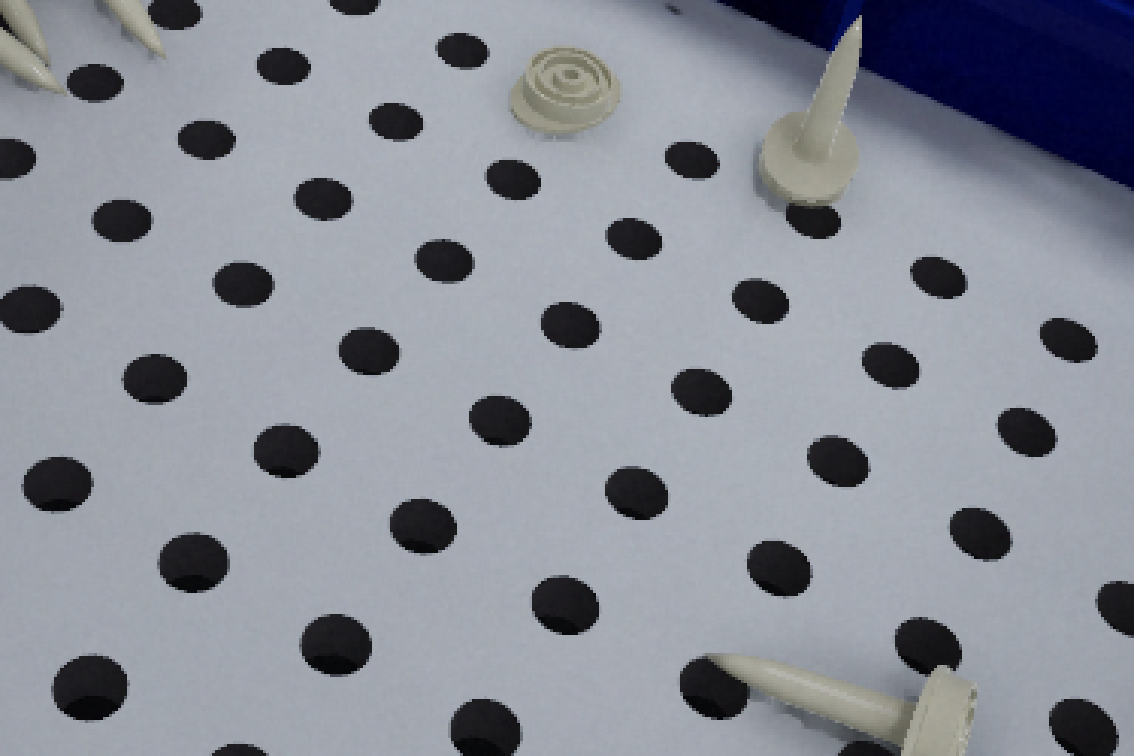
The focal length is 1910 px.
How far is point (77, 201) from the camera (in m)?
0.323
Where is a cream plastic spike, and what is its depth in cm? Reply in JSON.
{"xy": [796, 146], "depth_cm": 34.5}
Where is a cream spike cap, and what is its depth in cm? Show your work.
Pixel: (539, 98)
Edge pixels: (523, 72), (610, 115)
Size in the image = √((610 − 523)² + (115 − 72)²) = 97 px
Actual size ≈ 1.8 cm
Distance from the camera = focal length × actual size ÷ size in the image = 1910 × 1.8 ÷ 97 = 35.4 cm
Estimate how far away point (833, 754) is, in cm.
27.0
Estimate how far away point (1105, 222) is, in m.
0.354
